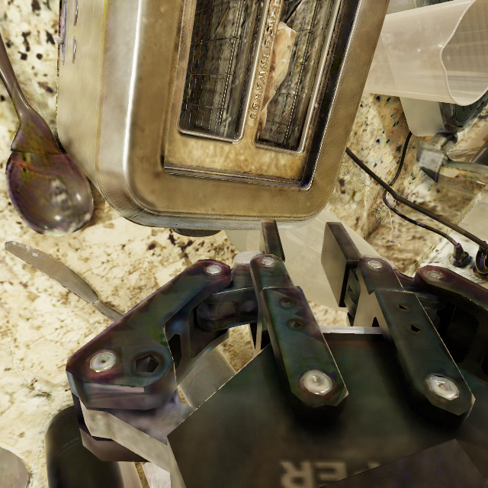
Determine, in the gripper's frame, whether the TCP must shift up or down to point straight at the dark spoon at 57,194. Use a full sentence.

To aim directly at the dark spoon at 57,194, the end effector must shift, in its own frame, down.

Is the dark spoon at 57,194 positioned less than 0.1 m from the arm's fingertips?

No

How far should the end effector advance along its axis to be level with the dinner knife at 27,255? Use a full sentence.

To be level with the dinner knife, the gripper must still advance 0.173 m.

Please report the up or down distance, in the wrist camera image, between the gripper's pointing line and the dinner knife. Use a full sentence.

The gripper's vertical error to the dinner knife, expressed in its own frame, is 0.100 m down.

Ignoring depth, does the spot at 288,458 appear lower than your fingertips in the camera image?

Yes.

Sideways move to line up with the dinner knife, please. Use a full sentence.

I need to move sideways to line up with the dinner knife, and the move is 0.244 m to the left.

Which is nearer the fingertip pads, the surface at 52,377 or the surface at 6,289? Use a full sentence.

Between the surface at 52,377 and the surface at 6,289, the closer to the fingers is the surface at 6,289.

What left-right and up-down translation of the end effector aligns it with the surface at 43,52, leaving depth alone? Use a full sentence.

The horizontal and vertical correction to target the surface at 43,52 is 0.198 m to the left and 0.083 m up.

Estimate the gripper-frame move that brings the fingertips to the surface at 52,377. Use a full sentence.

Measured from the fingertips in the gripper frame, the surface at 52,377 lies 0.253 m to the left, 0.261 m down and 0.166 m forward.

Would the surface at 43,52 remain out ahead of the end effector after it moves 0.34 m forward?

No

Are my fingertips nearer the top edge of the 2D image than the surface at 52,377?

Yes.

